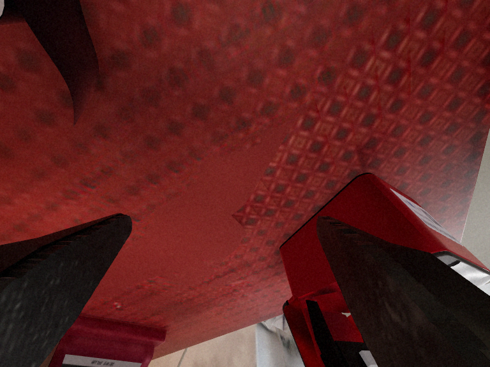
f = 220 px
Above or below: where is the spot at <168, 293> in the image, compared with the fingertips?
below
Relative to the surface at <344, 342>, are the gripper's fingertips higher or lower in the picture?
higher
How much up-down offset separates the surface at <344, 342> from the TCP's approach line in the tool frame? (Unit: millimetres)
down 175
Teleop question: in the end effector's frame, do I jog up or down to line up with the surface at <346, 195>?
down
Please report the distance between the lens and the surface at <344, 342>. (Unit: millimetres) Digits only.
216
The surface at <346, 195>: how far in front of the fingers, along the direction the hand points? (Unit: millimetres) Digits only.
142
